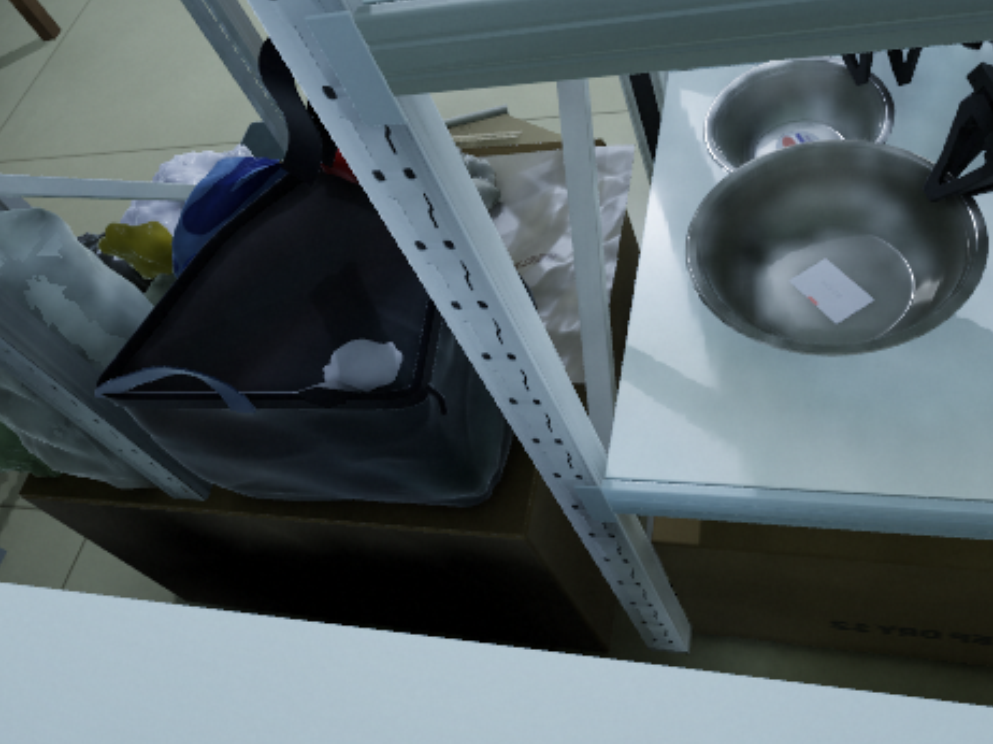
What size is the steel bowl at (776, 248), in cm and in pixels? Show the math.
Physical size ≈ 21.6 cm
Opposite edges: (685, 248), (988, 248)
Apparent size = 988 - 685 = 303 px
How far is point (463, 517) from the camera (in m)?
0.91
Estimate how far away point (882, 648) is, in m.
1.04
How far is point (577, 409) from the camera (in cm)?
73.0
